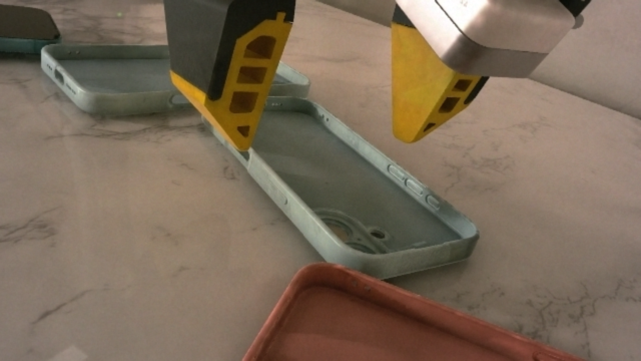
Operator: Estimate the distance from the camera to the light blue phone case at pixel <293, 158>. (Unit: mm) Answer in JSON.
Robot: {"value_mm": 266}
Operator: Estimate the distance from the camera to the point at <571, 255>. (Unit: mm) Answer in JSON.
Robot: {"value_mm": 257}
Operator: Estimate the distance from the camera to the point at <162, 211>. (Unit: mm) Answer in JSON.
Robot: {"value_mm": 205}
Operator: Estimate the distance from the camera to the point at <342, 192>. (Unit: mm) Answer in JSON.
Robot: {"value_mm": 247}
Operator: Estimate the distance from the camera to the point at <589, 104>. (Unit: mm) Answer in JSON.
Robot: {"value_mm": 566}
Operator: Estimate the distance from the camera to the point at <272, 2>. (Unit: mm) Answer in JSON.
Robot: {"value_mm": 177}
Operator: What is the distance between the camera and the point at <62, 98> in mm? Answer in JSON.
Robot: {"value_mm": 268}
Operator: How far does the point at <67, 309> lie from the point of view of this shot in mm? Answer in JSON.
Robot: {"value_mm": 152}
